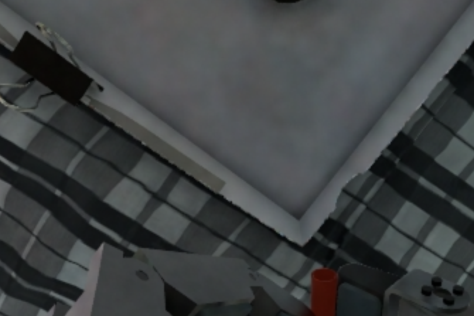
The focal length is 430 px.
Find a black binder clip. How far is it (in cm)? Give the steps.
Pixel: (67, 78)
Endpoints: (8, 106), (72, 54)
Span in the image = √((72 - 8)² + (106 - 54)²) = 82 px
Actual span ≈ 3.2 cm
Distance = focal length × actual span / span in the image = 430 × 3.2 / 82 = 16.8 cm
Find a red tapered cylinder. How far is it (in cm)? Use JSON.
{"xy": [323, 311], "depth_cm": 17.6}
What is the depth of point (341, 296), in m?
0.17
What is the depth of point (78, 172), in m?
0.22
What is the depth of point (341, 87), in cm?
21.9
